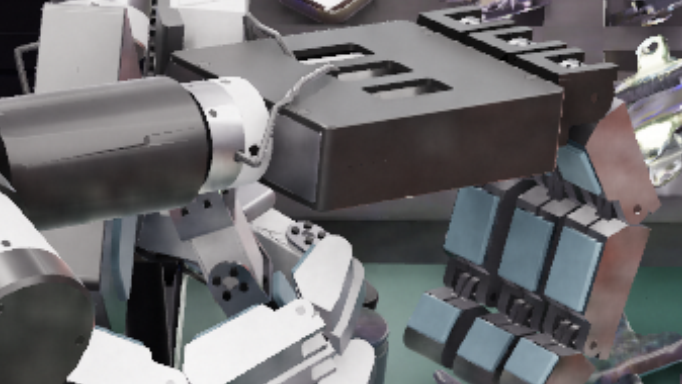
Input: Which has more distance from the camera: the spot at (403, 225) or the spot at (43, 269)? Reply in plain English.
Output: Of the spot at (43, 269) and the spot at (403, 225), the more distant from the viewpoint is the spot at (403, 225).
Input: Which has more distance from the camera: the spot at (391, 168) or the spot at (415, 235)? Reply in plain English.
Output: Of the spot at (415, 235) and the spot at (391, 168), the more distant from the viewpoint is the spot at (415, 235).
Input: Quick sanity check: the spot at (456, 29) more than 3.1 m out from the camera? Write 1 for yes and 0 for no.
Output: 0
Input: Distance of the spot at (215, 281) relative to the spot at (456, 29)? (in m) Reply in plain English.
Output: The straight-line distance between the spot at (456, 29) and the spot at (215, 281) is 0.14 m.
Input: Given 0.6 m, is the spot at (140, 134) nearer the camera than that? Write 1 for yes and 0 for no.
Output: 0
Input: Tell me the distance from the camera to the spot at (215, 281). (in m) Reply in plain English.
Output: Along the camera's viewing axis, the spot at (215, 281) is 1.58 m out.
